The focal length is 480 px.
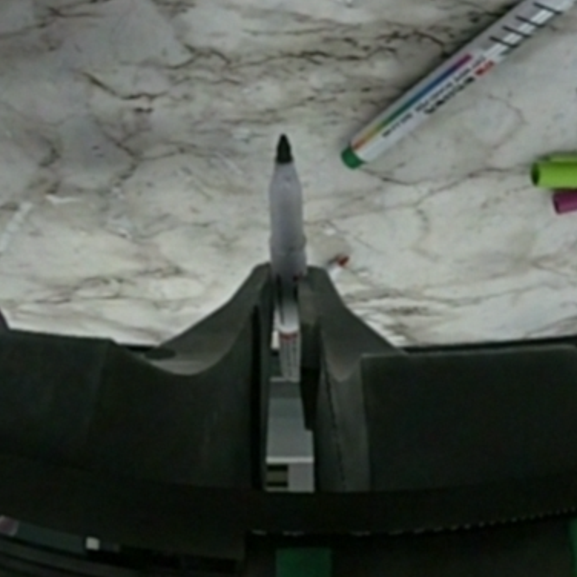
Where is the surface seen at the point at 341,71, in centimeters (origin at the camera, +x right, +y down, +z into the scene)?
(1.7, -7.2, 14.8)

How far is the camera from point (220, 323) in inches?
3.89

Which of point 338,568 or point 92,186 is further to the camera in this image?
point 92,186

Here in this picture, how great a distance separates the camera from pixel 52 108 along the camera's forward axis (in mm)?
160

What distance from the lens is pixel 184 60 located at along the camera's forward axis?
5.68 inches

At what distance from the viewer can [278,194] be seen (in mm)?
107

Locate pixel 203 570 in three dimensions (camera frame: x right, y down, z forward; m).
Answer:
(-0.015, 0.048, 0.071)

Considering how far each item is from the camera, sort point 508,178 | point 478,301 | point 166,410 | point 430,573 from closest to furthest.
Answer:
point 430,573 → point 166,410 → point 508,178 → point 478,301

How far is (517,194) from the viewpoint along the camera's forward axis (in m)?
0.203

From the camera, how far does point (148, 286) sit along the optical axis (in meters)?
0.280

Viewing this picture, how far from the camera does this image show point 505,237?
0.234 meters

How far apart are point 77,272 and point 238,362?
0.680ft

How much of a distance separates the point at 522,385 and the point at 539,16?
13.0 centimetres

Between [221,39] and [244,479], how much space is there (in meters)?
0.127

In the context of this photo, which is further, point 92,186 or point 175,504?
point 92,186

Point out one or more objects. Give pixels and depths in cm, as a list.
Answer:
- green pen cap (565, 169): 17.5 cm
- white pen (283, 183): 10.4 cm

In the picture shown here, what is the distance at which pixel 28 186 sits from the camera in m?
0.200
